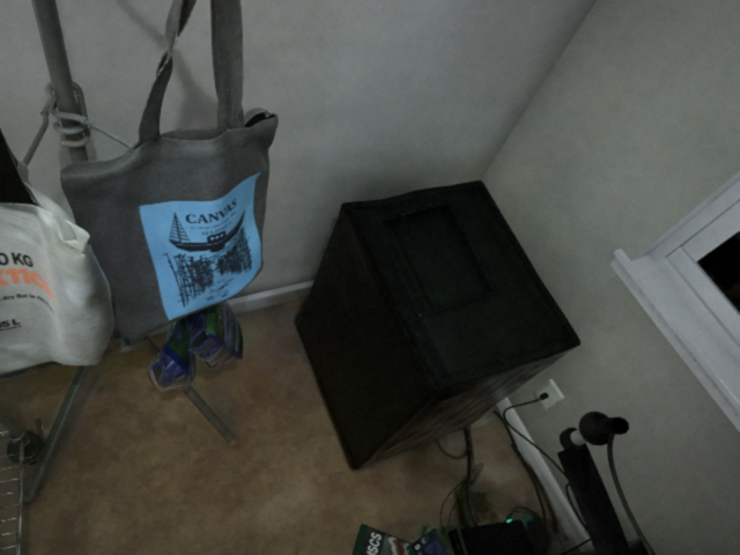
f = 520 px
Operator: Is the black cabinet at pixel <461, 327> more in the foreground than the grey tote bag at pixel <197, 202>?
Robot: No.
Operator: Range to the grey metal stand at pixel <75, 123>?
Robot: 85.1 cm.
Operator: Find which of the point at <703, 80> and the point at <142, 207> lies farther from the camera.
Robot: The point at <703, 80>.
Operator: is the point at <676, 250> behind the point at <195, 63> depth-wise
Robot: Yes.
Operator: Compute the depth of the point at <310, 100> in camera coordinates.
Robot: 124.6 cm.
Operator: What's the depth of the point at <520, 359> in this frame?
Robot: 130.4 cm.
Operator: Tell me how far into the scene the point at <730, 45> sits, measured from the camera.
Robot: 109.5 cm.
